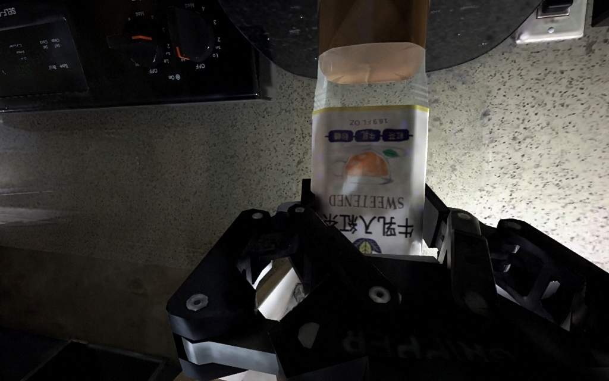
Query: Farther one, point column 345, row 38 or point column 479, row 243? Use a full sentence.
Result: Between point column 345, row 38 and point column 479, row 243, the greater distance from the camera belongs to point column 345, row 38.
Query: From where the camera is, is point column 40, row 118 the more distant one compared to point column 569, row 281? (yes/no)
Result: Yes.
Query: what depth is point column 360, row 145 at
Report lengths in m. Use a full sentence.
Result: Relative to the camera, point column 360, row 145 sits at a depth of 0.130m.
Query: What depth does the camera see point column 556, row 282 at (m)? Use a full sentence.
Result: The camera sees point column 556, row 282 at a depth of 0.098m.
